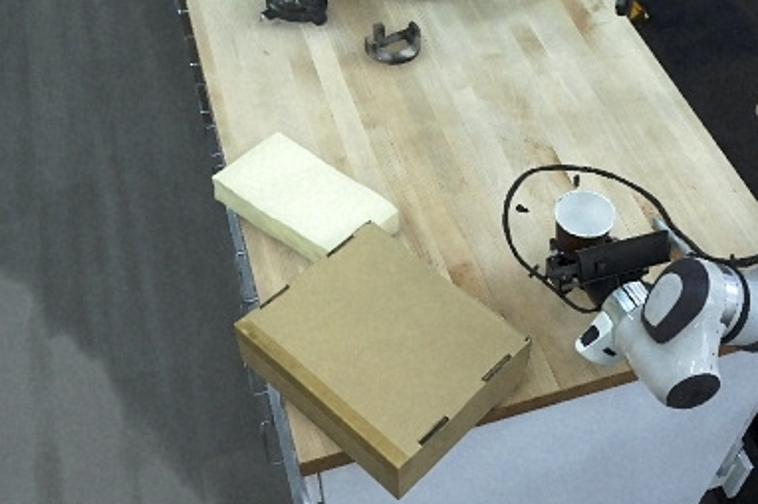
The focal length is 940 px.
Query: How wide is the brown cardboard box at (320, 348) from the gripper's point of view?
Result: 1.0 feet
Query: Give the 3D distance separating the brown cardboard box at (320, 348) and the pale yellow block at (298, 217).
Result: 0.8 feet
Query: How do the brown cardboard box at (320, 348) and the pale yellow block at (298, 217) compare, which is closer to the camera?
Result: The brown cardboard box
